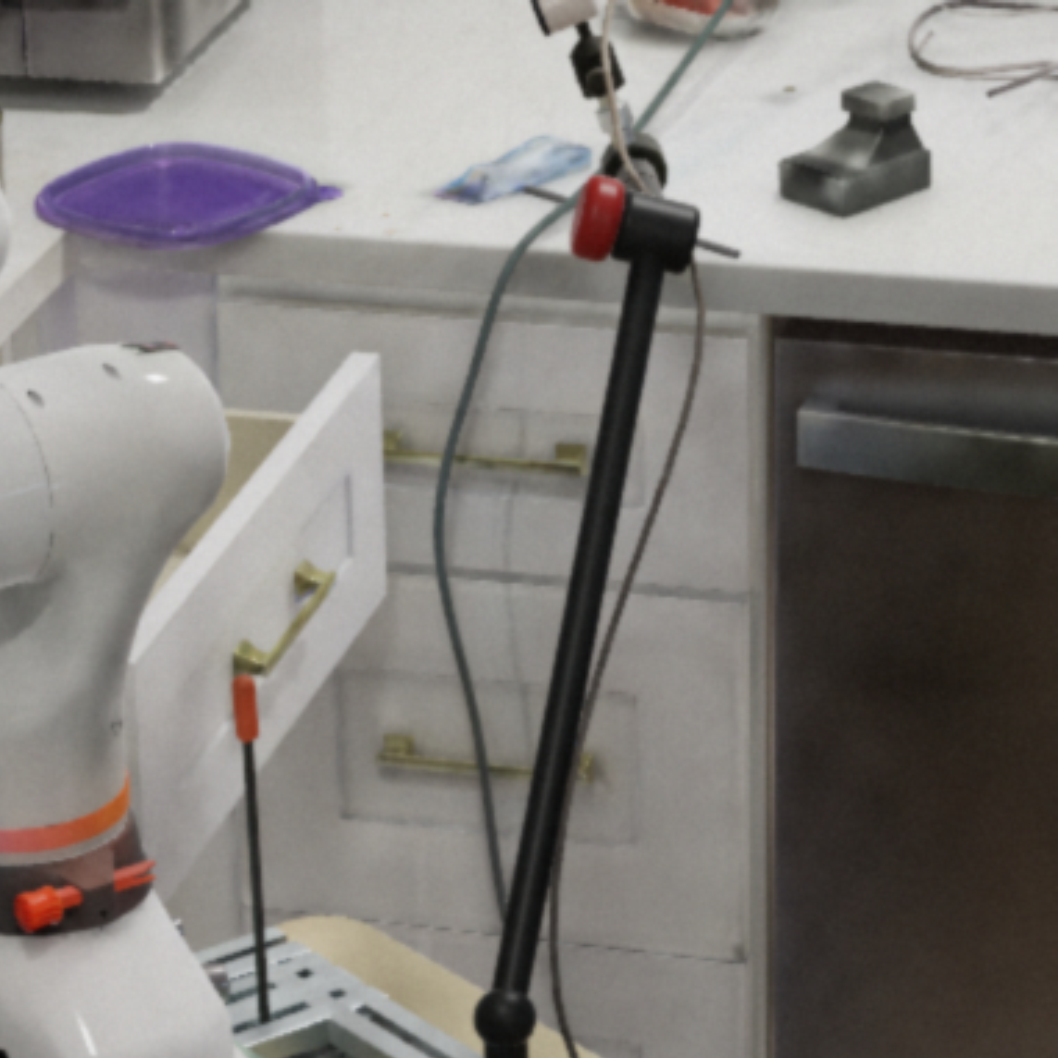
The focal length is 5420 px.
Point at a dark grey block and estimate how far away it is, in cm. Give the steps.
Location: (862, 170)
Edges: (777, 176), (915, 130)
Apparent span = √((915 - 777)² + (176 - 130)²) = 145 px
True span ≈ 10.0 cm
Depth = focal length × true span / apparent span = 5420 × 10.0 / 145 = 373.8 cm
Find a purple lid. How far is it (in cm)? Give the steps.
Location: (234, 181)
Edges: (36, 195), (340, 195)
Apparent span = 340 - 36 = 304 px
True span ≈ 21.0 cm
Depth = focal length × true span / apparent span = 5420 × 21.0 / 304 = 374.4 cm
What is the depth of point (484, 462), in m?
3.696
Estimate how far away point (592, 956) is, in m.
3.851
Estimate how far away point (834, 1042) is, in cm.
381.6
